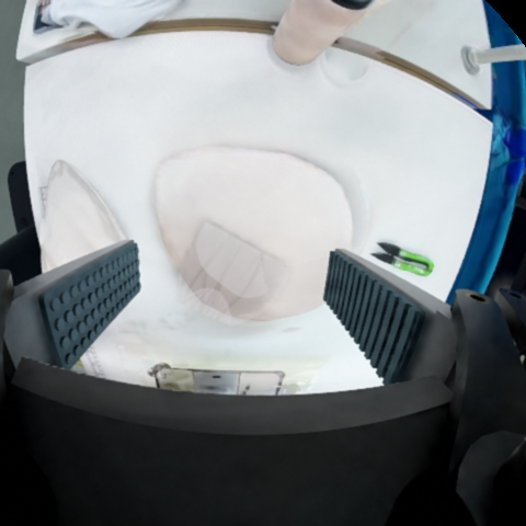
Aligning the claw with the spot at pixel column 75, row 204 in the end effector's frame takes 15.1 cm left and 3.0 cm up.
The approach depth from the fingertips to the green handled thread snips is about 12.7 cm.
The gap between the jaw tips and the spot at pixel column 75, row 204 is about 18.3 cm.
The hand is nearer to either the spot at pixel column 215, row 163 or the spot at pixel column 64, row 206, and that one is the spot at pixel column 215, row 163.
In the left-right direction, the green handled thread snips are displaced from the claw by 16.1 cm right.
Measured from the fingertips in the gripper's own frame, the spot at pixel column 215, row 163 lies 1.6 cm left, 5.7 cm up and 9.9 cm forward.
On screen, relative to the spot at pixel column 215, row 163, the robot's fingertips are lower.
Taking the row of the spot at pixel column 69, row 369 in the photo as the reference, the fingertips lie above it.
